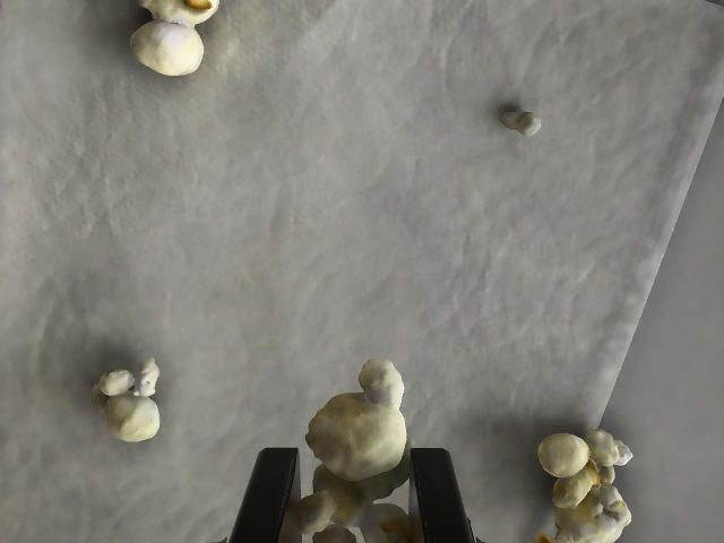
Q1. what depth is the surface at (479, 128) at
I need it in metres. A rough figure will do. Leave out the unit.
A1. 0.19

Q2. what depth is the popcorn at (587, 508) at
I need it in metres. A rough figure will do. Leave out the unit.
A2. 0.20

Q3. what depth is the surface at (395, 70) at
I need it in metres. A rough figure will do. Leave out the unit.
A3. 0.19

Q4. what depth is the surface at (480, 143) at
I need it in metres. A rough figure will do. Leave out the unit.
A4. 0.19

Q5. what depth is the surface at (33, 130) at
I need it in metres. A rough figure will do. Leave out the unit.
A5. 0.19

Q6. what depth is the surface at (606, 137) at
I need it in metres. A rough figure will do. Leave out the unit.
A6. 0.19

